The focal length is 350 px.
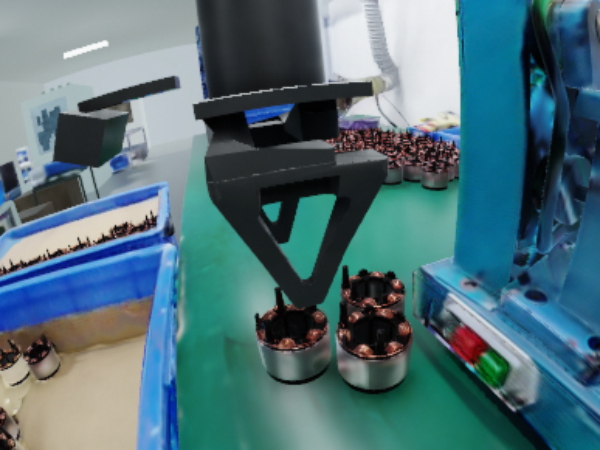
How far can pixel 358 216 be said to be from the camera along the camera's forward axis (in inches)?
5.57

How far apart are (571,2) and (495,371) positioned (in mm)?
191

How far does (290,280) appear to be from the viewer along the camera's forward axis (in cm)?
15.6

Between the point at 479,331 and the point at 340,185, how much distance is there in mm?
117

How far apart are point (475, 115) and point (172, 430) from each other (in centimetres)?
30.5

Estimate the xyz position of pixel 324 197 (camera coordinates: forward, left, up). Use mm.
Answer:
(576, -40, 45)

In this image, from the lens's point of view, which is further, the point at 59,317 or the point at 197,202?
the point at 197,202

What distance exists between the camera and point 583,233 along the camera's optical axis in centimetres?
12.7

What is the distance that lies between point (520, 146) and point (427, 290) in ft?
0.354

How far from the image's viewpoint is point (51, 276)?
0.391 meters

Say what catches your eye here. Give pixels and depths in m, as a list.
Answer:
- copper wound stator (372, 351): 0.194 m
- blue machine (537, 298): 0.152 m

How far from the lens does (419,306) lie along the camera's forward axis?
0.745 ft

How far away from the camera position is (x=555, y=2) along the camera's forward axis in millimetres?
112

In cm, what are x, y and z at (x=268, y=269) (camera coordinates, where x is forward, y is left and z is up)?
(14.9, 1.3, -1.9)

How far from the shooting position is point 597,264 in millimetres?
120

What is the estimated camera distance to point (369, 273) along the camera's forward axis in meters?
0.275

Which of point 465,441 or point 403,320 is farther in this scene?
point 403,320

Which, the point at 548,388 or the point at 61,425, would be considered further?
the point at 61,425
